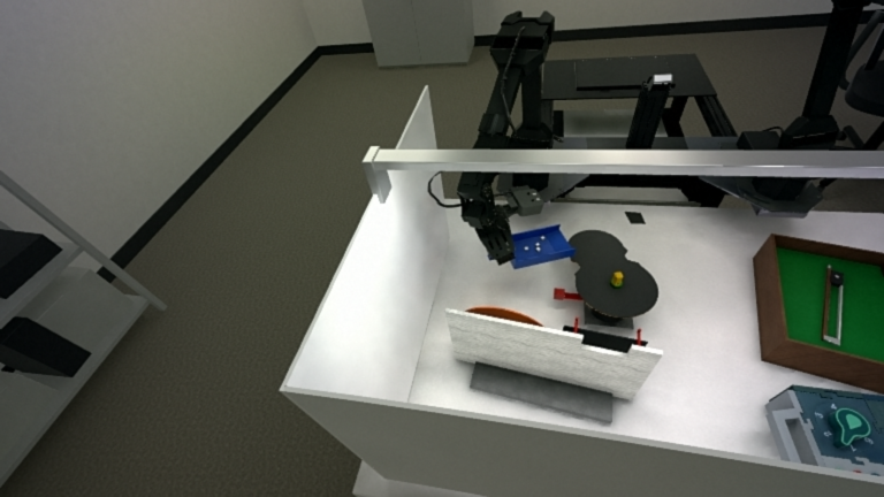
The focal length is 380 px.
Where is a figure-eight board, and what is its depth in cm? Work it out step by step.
Location: (602, 261)
Endpoints: (571, 237), (642, 314)
Span in pixels = √((642 - 571)² + (314 - 237)²) = 105 px
True span ≈ 24.3 cm
Depth = focal length × true span / span in pixels = 380 × 24.3 / 105 = 87.9 cm
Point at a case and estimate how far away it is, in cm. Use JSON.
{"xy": [783, 336], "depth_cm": 71.3}
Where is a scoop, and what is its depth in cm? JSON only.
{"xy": [553, 247], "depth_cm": 85.1}
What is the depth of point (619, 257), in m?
0.868
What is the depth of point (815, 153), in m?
0.416
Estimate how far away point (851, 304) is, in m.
0.769
